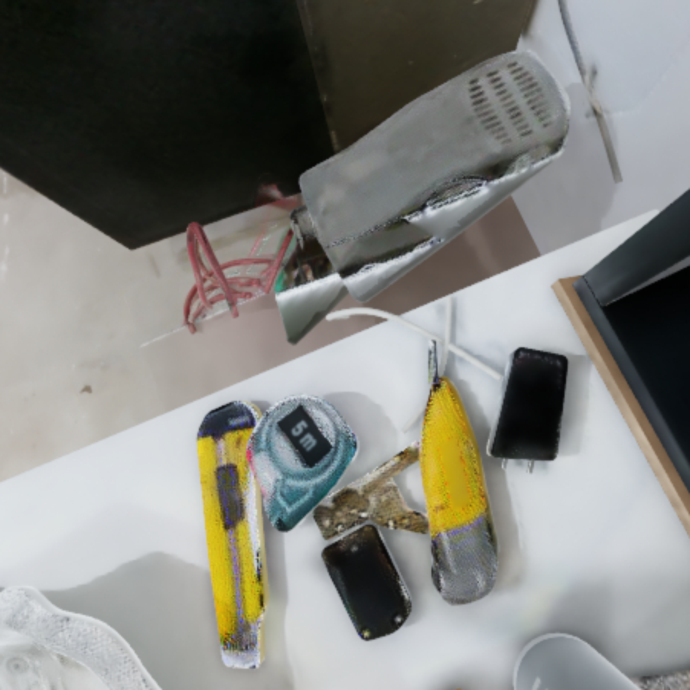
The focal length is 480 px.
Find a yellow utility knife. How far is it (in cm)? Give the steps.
Pixel: (240, 572)
Opposite edges: (227, 404), (239, 668)
Size in pixels = √((239 − 227)² + (668 − 404)²) = 264 px
Actual size ≈ 14.7 cm
Distance from the camera = focal length × actual size / size in pixels = 480 × 14.7 / 264 = 26.7 cm
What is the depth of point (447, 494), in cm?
26.3
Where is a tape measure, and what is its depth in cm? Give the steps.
Pixel: (308, 461)
Opposite edges: (260, 489), (338, 411)
Size in pixels = √((338 − 260)² + (489 − 411)²) = 110 px
Actual size ≈ 6.2 cm
Distance from the camera = focal length × actual size / size in pixels = 480 × 6.2 / 110 = 27.1 cm
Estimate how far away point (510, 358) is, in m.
0.284
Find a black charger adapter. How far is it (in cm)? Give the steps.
Pixel: (533, 393)
Opposite edges: (520, 458), (542, 350)
Size in pixels = √((542 − 520)² + (458 − 350)²) = 110 px
Actual size ≈ 6.1 cm
Distance from the camera = focal length × actual size / size in pixels = 480 × 6.1 / 110 = 26.6 cm
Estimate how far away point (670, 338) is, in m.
0.256
